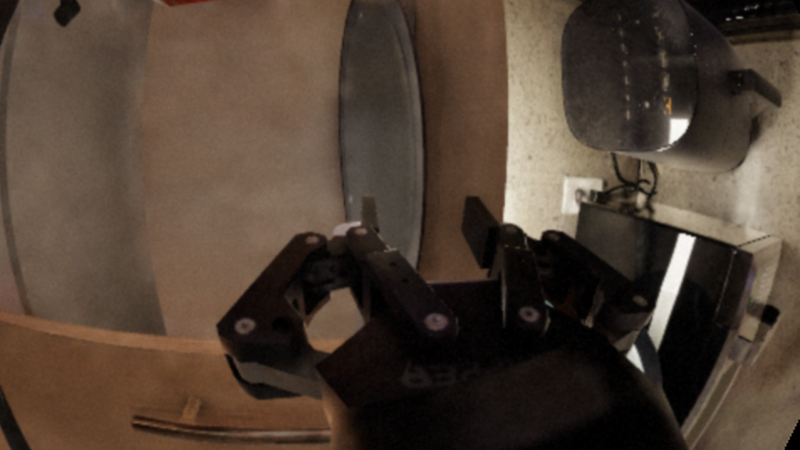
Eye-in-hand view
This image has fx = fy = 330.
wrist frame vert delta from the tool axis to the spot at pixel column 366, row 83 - up 6 centimeters
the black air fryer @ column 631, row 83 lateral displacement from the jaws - right 34 centimeters
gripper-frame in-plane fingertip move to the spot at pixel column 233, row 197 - left 22 centimeters, down 9 centimeters
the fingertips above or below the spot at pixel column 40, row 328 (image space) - above
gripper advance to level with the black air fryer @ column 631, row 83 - 21 centimeters
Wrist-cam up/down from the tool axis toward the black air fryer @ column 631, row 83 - up
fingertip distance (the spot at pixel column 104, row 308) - 39 centimeters
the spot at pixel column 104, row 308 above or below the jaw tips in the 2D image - below
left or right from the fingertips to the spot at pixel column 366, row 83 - left
